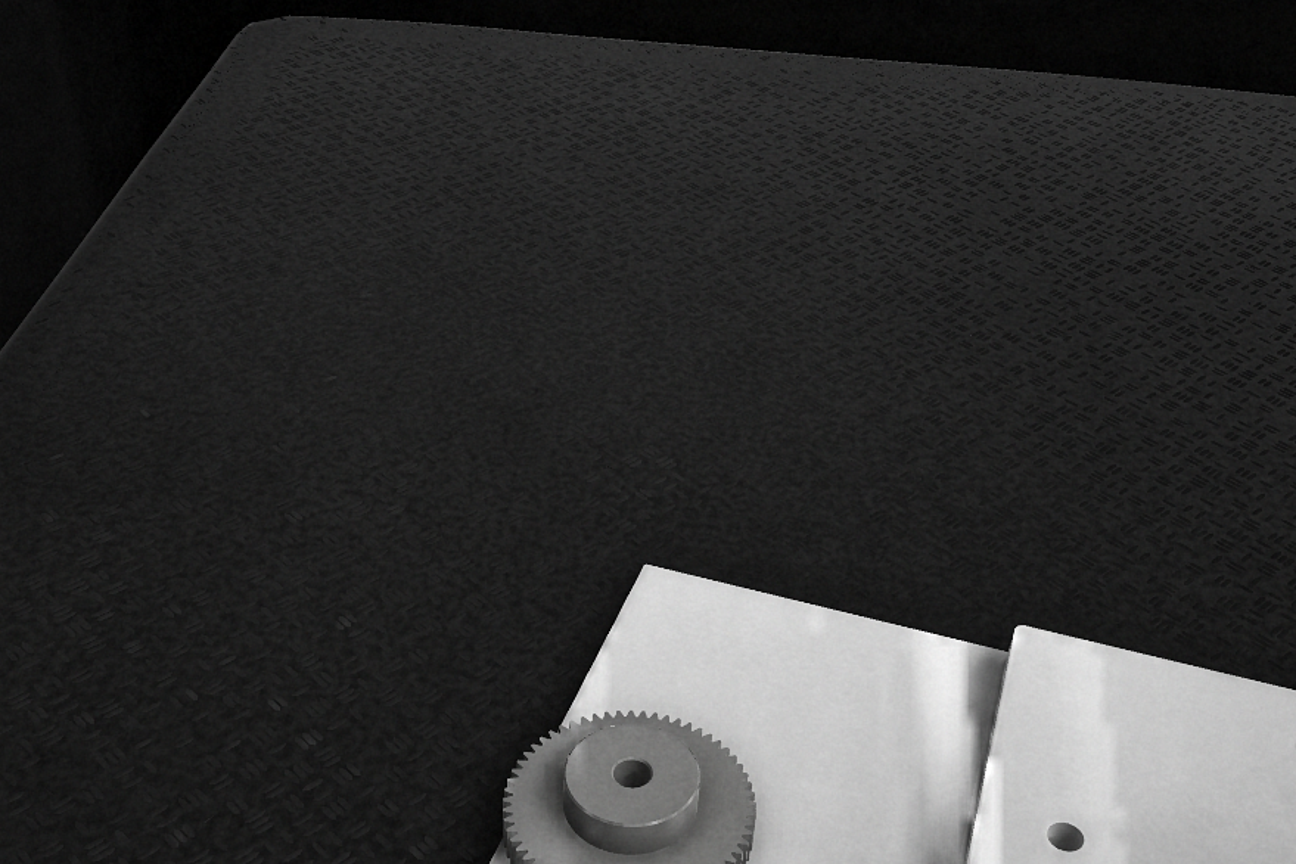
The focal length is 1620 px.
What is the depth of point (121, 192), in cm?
66.9
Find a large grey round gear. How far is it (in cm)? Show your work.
Position in the image: (658, 816)
Edge pixels: (503, 821), (754, 821)
Size in the image = 754 − 503 = 251 px
Actual size ≈ 6.2 cm
Depth = focal length × actual size / size in the image = 1620 × 6.2 / 251 = 40.0 cm
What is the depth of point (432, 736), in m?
0.438
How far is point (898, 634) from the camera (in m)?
0.477
